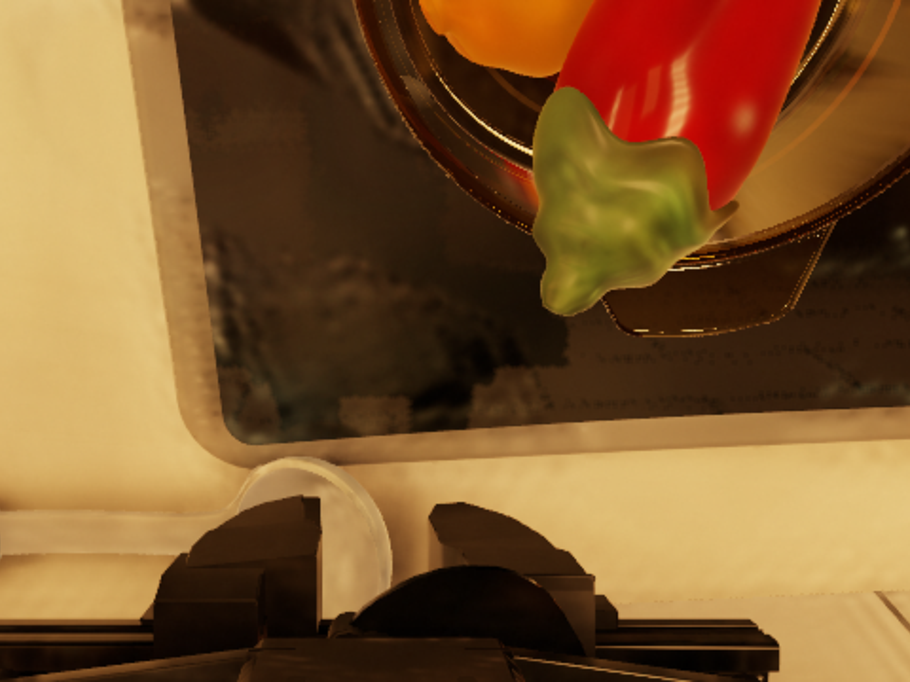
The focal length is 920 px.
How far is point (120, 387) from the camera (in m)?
0.175
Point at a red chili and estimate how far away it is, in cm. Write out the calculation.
Location: (634, 143)
Edge pixels: (550, 98), (744, 181)
Apparent span = √((744 - 550)² + (181 - 98)²) = 211 px
Physical span ≈ 2.4 cm
Distance = focal length · physical span / apparent span = 920 · 2.4 / 211 = 10.5 cm
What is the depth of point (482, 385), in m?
0.171
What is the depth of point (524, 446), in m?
0.175
